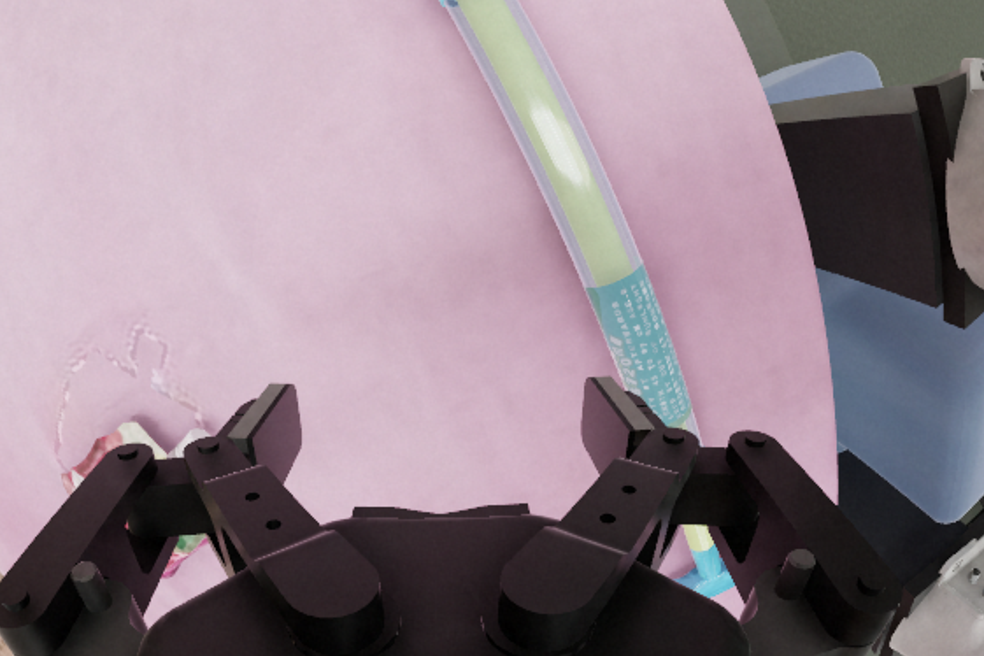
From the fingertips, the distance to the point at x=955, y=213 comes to 13.3 inches.
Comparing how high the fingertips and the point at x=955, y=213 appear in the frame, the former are lower.
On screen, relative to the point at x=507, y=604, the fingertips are higher.
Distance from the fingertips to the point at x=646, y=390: 4.4 inches.
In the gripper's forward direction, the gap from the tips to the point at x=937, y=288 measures 3.3 inches.
